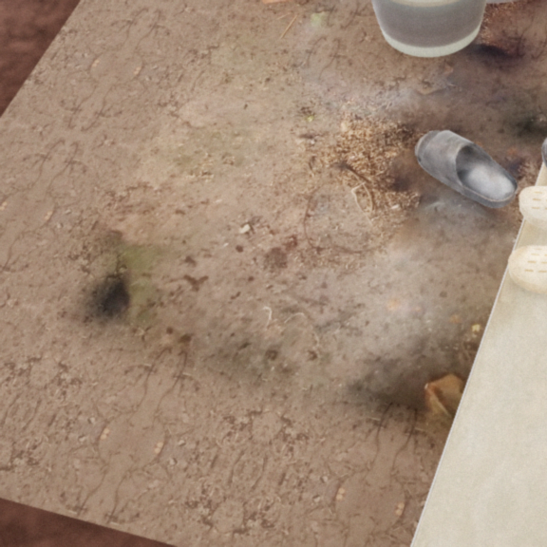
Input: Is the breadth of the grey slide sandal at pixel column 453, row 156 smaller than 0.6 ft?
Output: yep
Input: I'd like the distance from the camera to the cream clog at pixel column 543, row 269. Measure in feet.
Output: 7.8 ft
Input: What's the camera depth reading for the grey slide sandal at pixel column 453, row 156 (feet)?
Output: 8.9 ft
